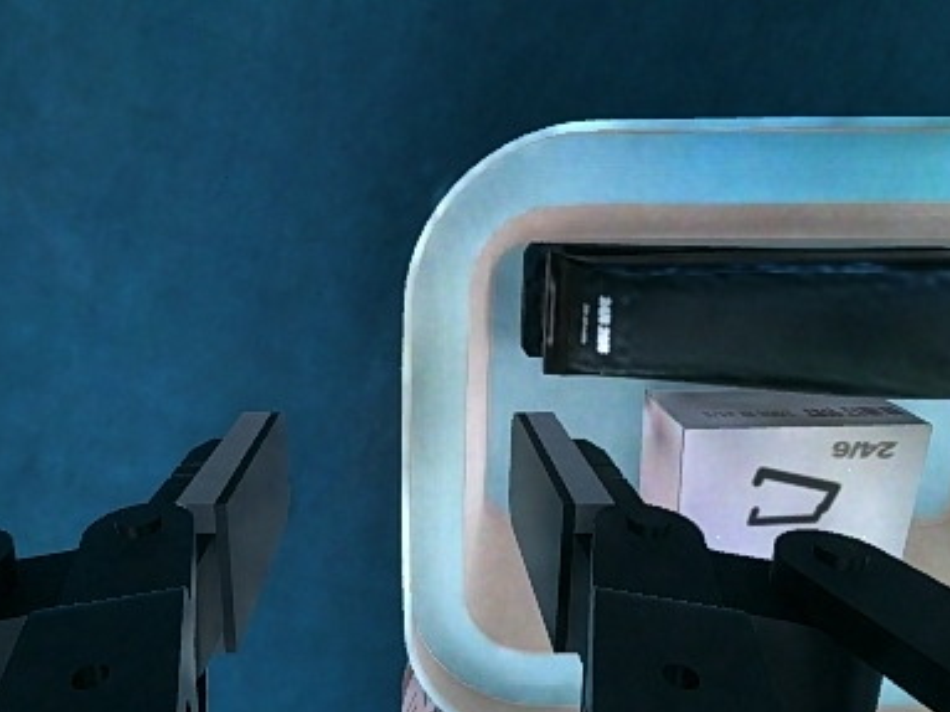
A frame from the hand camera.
Q1. How far ahead of the fingertips, in the direction they point, is the black stapler at (839, 323) in m? Answer in JSON.
A1. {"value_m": 0.020}

Q2. What's the distance from the claw tips to the point at (467, 222) in m? Answer in JSON.
A2. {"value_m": 0.049}

Q3. Which direction and how far sideways to align the fingertips with the black stapler at (839, 323) in m? Answer in JSON. Use signs: + is left.
A3. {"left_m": -0.087}

Q4. In the gripper frame, what's the up/down move from the current aim to the black stapler at (839, 323) in m? Answer in JSON. Count up as positive.
A4. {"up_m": 0.023}

Q5. What is the distance that the fingertips are from the point at (618, 326) in m? Answer in JSON.
A5. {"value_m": 0.060}

